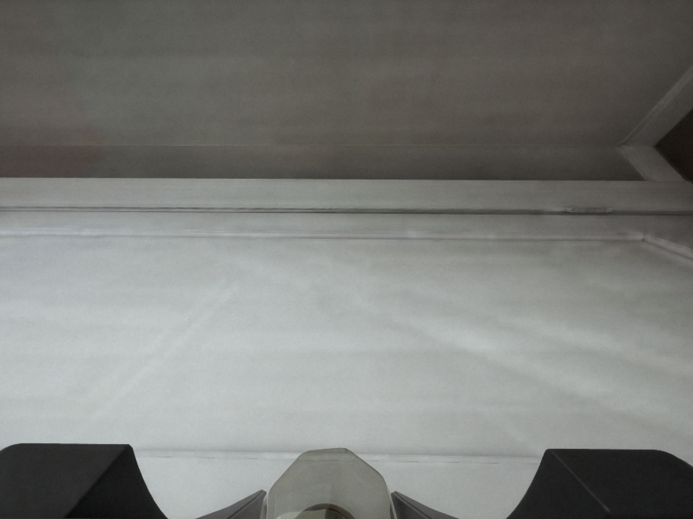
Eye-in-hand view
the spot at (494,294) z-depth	42.6 cm.
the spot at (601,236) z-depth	63.7 cm.
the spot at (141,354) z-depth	28.8 cm.
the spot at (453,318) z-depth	36.8 cm.
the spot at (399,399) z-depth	25.5 cm.
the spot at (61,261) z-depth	47.1 cm.
